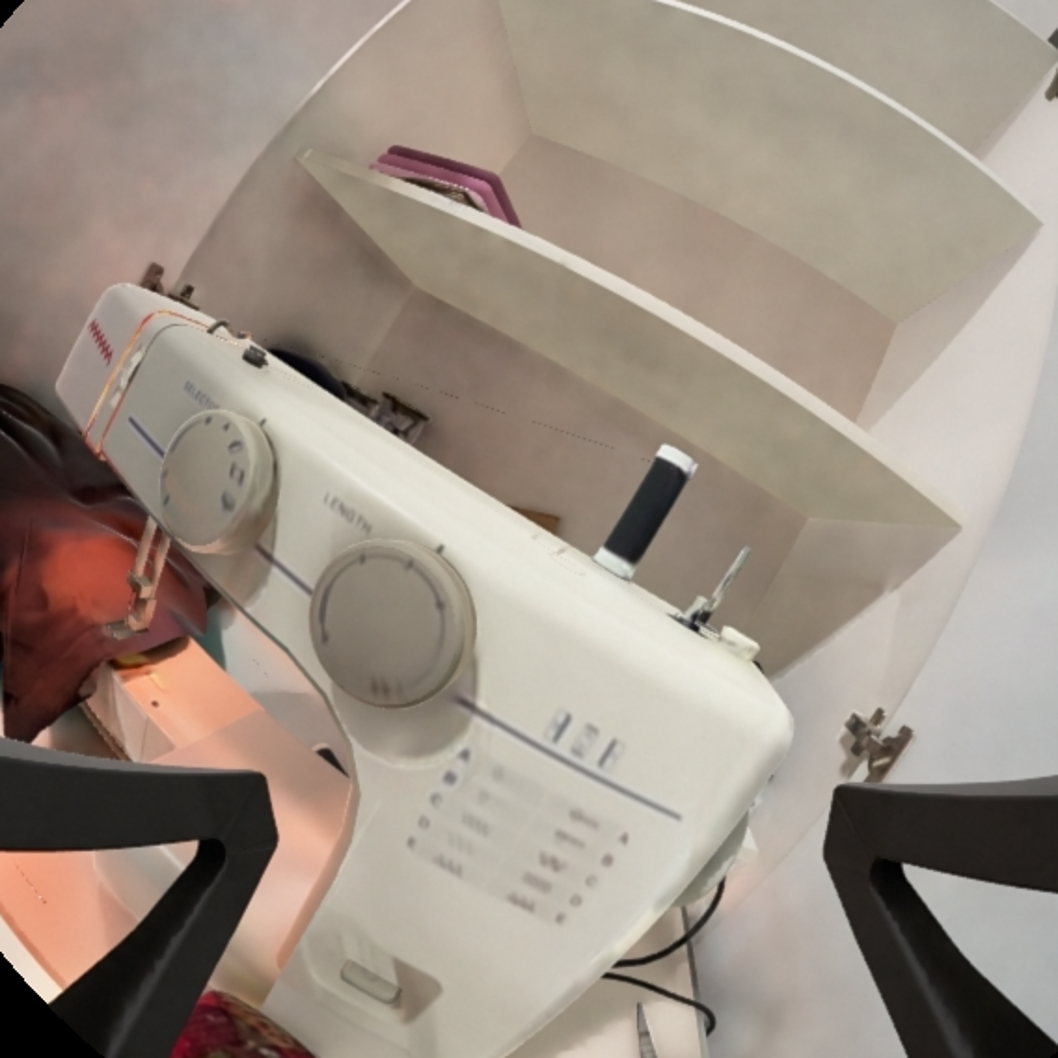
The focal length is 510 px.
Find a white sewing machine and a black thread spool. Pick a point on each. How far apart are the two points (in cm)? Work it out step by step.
White sewing machine: pixel (490, 854), depth ≈ 11.8 cm
Black thread spool: pixel (630, 542), depth ≈ 20.6 cm
Gap in the image plane ≈ 9.4 cm
Depth gap = 20.6 - 11.8 = 8.8 cm
Straight-line distance = sqrt(gap in the image plane^2 + depth gap^2) = sqrt(9.4^2 + 8.8^2) = 12.9 cm
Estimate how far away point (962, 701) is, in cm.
28.0
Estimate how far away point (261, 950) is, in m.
0.114
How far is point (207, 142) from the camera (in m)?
0.342
